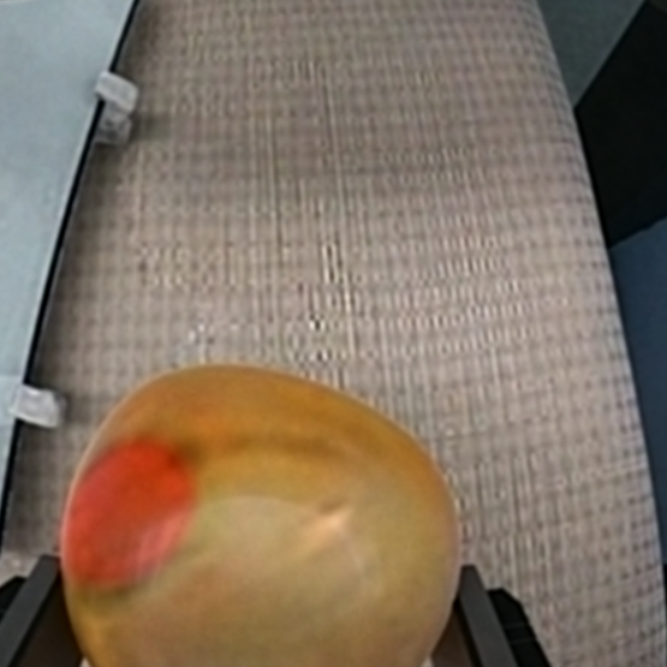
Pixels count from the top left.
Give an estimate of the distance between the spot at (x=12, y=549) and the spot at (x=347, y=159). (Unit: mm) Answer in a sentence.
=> The distance from the spot at (x=12, y=549) to the spot at (x=347, y=159) is 239 millimetres.
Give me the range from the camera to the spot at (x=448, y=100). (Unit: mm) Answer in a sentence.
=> Judging by eye, the spot at (x=448, y=100) is 294 millimetres from the camera.
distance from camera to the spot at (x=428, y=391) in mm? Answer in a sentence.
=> The estimated depth of the spot at (x=428, y=391) from the camera is 263 millimetres.
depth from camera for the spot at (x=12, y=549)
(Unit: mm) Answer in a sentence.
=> The photo places the spot at (x=12, y=549) at a depth of 235 millimetres.
